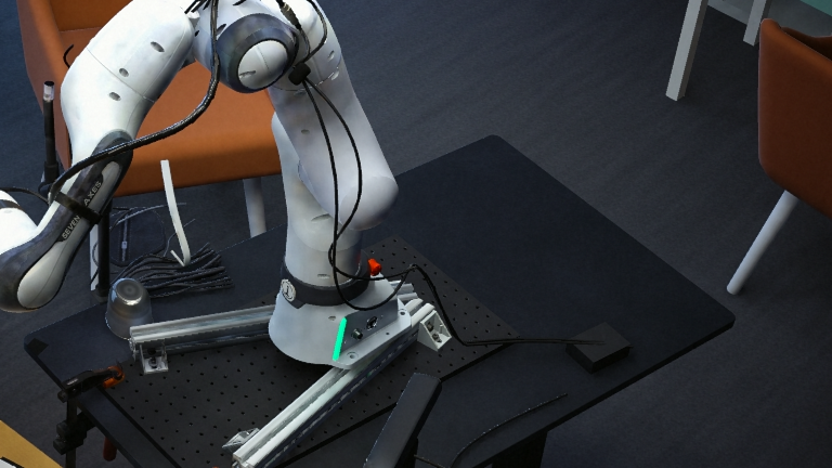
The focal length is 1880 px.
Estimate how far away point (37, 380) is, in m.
3.849
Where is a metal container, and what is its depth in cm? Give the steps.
Position in the image: (120, 303)
Edge pixels: (106, 312), (150, 305)
Size in pixels = sqrt((150 - 106)^2 + (312 - 305)^2) = 45 px
Physical size ≈ 7.2 cm
Distance from the camera = focal length * physical size / size in pixels = 1880 * 7.2 / 45 = 300.8 cm
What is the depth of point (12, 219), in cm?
232.5
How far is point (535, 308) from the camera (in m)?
3.077
